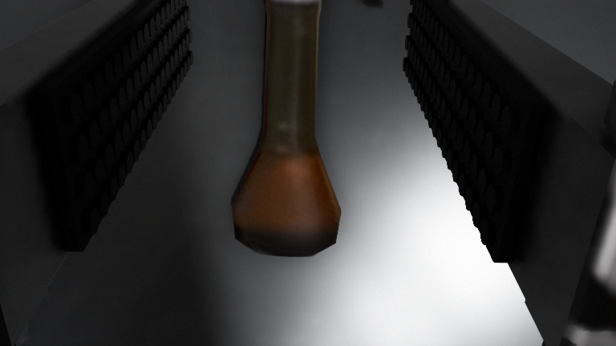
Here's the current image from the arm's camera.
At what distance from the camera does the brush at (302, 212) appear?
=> 0.169 meters
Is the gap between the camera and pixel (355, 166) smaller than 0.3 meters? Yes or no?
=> yes
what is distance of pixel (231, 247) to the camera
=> 0.180 meters
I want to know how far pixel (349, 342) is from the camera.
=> 0.189 meters
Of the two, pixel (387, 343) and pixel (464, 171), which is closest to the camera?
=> pixel (464, 171)
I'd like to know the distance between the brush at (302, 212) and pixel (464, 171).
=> 0.090 meters
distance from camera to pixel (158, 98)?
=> 0.104 meters
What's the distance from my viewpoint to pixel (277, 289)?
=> 0.184 meters
